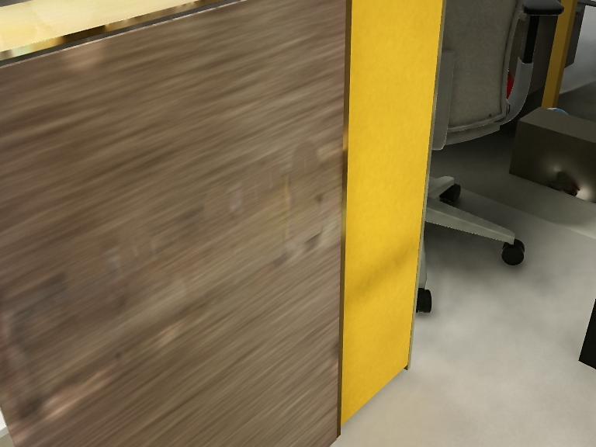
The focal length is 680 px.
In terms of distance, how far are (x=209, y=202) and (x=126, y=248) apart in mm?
137

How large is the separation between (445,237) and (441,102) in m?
0.638

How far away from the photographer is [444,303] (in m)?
1.867

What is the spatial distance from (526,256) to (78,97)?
5.372 ft

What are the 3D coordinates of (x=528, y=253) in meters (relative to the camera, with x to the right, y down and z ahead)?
(0.698, 0.091, 2.060)

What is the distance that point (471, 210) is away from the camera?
2274 millimetres

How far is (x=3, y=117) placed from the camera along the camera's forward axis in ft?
2.158

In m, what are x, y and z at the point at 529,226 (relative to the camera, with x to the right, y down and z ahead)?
(0.745, 0.011, 2.184)

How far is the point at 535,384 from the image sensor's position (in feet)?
5.270

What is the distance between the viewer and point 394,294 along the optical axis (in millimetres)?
1451

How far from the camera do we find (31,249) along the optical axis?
734mm

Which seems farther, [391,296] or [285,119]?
[391,296]

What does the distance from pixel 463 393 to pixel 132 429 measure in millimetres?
886

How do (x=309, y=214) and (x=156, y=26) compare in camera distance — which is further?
(x=309, y=214)

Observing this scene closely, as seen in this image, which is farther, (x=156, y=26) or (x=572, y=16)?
(x=572, y=16)

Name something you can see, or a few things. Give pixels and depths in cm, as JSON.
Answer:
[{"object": "dark box", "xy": [559, 163], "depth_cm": 233.2}]

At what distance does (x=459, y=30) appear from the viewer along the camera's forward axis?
156.2 cm

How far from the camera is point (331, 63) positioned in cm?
100.3
